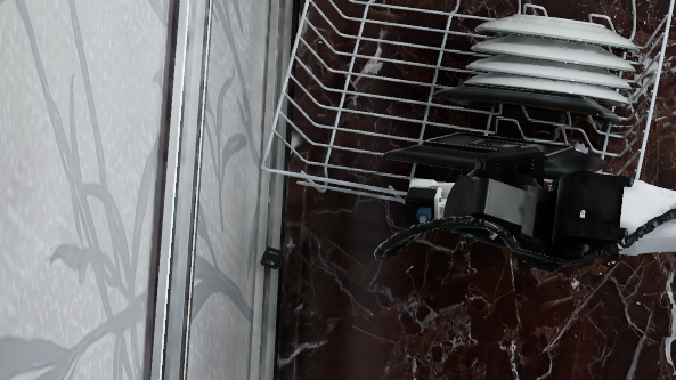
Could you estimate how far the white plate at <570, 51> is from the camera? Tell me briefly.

Maybe 2.24 m.

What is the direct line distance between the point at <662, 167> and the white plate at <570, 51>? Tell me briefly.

About 0.21 m apart.

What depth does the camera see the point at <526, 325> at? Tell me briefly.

Close to 2.31 m.

